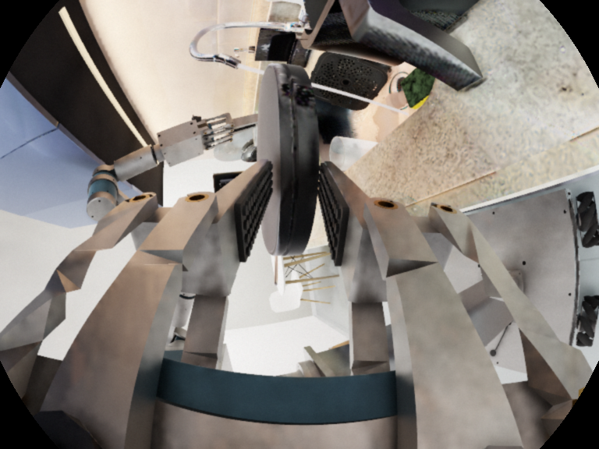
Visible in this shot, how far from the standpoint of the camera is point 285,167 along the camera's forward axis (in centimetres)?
12.0

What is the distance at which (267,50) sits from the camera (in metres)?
0.476

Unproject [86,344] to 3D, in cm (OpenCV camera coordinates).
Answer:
(-2.1, 1.2, 1.3)

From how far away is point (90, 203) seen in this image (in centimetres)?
26.3

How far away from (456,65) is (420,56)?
0.113 feet

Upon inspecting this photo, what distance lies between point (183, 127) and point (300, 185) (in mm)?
357

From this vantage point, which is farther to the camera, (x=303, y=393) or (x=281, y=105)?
(x=281, y=105)

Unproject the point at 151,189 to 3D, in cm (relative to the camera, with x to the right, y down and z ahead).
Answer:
(-67.4, -15.8, 87.5)

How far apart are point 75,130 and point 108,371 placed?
2.105 feet

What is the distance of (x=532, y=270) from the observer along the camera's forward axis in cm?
41.1

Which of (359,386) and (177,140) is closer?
(359,386)

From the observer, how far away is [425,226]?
51 millimetres

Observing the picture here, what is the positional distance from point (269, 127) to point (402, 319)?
14.6cm

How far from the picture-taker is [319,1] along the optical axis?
0.679 feet

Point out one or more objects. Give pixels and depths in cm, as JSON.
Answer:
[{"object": "black perforated tray", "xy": [379, 72], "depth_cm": 43.7}]

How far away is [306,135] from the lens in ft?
0.388

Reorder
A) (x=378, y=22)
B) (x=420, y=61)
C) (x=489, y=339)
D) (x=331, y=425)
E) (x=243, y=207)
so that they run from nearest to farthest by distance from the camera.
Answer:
(x=331, y=425)
(x=243, y=207)
(x=378, y=22)
(x=420, y=61)
(x=489, y=339)

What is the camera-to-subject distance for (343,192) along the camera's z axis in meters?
0.073
